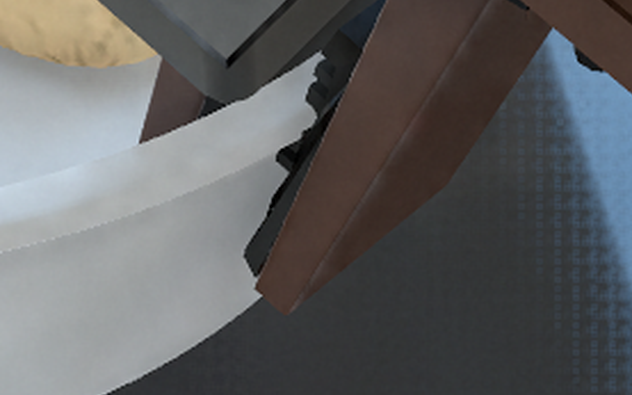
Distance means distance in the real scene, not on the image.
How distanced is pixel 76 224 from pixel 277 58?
4.6 cm

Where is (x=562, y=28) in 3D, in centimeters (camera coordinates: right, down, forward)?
(2.0, -1.4, 26.5)

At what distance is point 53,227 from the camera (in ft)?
0.948

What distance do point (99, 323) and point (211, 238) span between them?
13 millimetres

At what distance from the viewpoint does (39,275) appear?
0.301 metres

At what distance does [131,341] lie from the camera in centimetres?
32.4

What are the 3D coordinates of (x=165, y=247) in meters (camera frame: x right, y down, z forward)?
(-0.014, 0.005, 0.310)

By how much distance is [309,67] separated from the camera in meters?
0.305

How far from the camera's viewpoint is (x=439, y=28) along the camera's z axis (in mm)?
282

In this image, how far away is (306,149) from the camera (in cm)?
30.3

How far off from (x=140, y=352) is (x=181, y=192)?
0.121ft

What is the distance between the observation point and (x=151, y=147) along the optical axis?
29.6 cm

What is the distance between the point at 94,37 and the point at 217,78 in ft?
0.392

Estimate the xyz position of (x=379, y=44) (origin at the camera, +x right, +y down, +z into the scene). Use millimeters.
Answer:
(6, -13, 288)

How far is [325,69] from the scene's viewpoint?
0.969 ft

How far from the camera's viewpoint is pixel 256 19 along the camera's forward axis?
0.773ft
